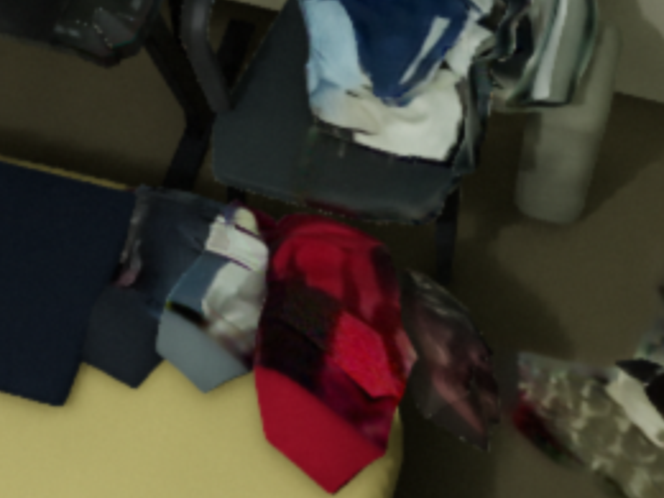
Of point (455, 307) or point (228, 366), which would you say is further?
point (455, 307)

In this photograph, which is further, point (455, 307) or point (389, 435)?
point (455, 307)

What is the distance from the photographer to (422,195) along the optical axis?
209.3 cm

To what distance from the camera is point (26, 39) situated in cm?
188.1

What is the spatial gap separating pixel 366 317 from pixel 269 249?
0.205 metres

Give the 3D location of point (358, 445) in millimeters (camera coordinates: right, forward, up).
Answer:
(42, 1897, -286)

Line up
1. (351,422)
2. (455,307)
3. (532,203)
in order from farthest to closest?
1. (532,203)
2. (455,307)
3. (351,422)

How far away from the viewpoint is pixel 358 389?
191.6 cm

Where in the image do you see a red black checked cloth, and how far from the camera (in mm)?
(333,292), 1963 mm

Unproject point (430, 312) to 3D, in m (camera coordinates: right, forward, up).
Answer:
(0.160, 2.059, -0.103)

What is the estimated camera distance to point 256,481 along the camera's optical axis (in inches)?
75.44

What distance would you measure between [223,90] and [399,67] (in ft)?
0.975

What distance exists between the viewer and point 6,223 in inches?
81.93

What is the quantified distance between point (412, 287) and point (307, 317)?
22.4cm

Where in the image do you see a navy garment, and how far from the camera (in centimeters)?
[389, 8], 211.9 centimeters

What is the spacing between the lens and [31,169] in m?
2.124

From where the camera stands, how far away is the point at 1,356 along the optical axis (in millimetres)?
1992

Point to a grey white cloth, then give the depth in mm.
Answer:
(197,315), 1972 mm

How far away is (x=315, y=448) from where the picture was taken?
1.898 metres

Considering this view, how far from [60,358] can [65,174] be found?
0.330m
